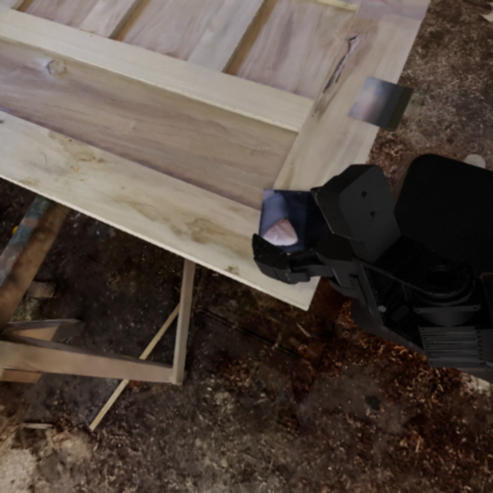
required jaw opening for the metal scraper at (368, 103) (cm)	9.6
the metal scraper at (368, 103) z distance from camera (cm)	68.5
the thin wood strip at (104, 411) distance from lens (cm)	123.9
measured distance the wooden sawhorse at (45, 215) to the thin wood strip at (104, 411) (cm)	84.0
